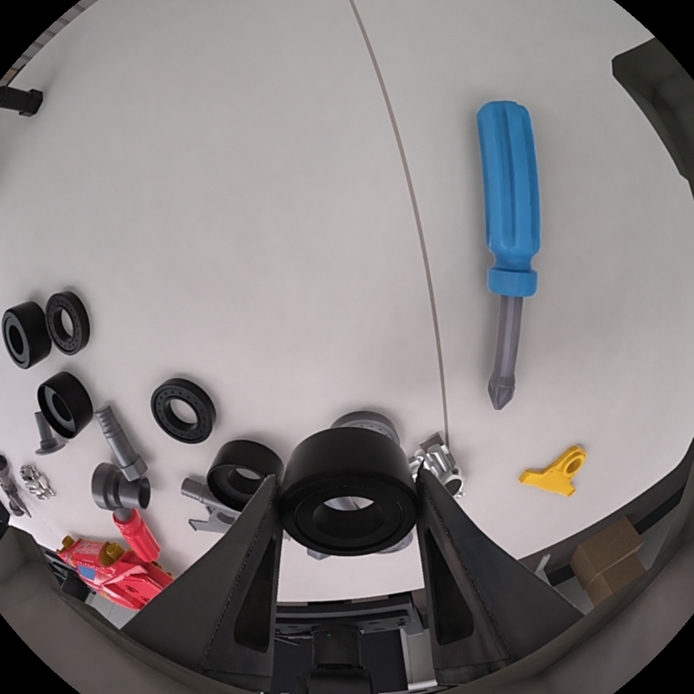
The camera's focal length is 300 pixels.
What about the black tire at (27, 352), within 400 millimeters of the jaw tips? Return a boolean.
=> true
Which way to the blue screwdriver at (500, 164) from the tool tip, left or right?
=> Right.
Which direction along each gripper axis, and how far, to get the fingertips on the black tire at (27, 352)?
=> The hand-frame displacement from the fingertips to the black tire at (27, 352) is 21.1 centimeters left, 2.8 centimeters up and 4.2 centimeters forward.
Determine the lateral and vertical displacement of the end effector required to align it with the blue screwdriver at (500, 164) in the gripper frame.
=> It's 6.3 centimeters right and 10.7 centimeters up in the gripper's frame.
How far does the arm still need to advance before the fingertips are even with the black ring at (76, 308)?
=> It's 6.1 centimeters.
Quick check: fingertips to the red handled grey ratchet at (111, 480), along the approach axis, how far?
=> About 3.0 centimeters along the axis.
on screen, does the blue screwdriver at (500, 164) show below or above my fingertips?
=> The blue screwdriver at (500, 164) appears above the fingertips in the photo.
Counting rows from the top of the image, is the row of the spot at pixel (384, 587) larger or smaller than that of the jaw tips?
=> The row number is larger for the spot at pixel (384, 587).
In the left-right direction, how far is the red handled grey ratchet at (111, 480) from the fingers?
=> About 17.2 centimeters left.
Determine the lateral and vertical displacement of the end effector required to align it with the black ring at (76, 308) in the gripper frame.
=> Aligning the claw with the black ring at (76, 308) in the gripper's own frame takes 16.0 centimeters left and 4.8 centimeters up.
